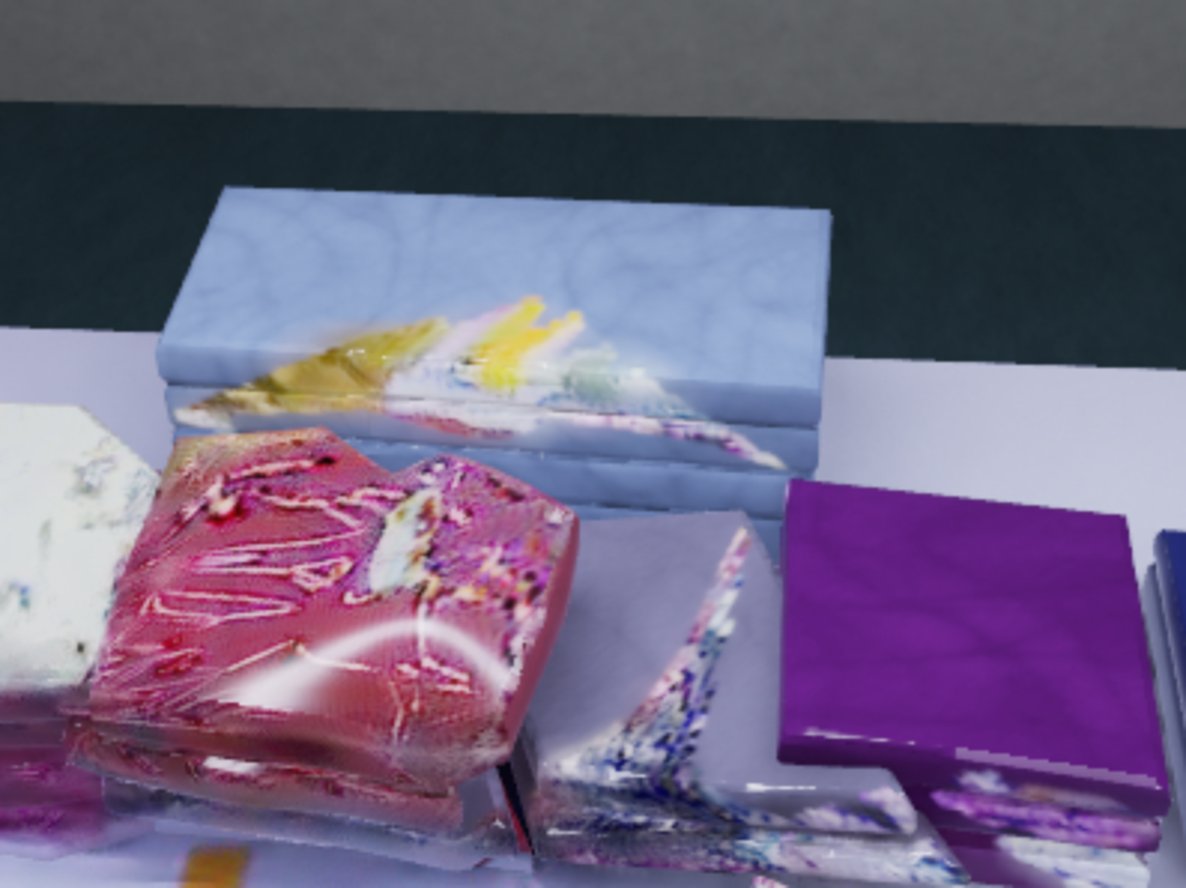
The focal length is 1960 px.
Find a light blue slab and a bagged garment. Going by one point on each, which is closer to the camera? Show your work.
Light blue slab: pixel (664, 339), depth ~ 192.2 cm
Bagged garment: pixel (969, 814), depth ~ 164.7 cm
Compare the depths: 164.7 < 192.2
Answer: bagged garment
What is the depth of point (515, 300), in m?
1.98
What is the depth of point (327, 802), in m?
1.66
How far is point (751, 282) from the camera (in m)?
1.99
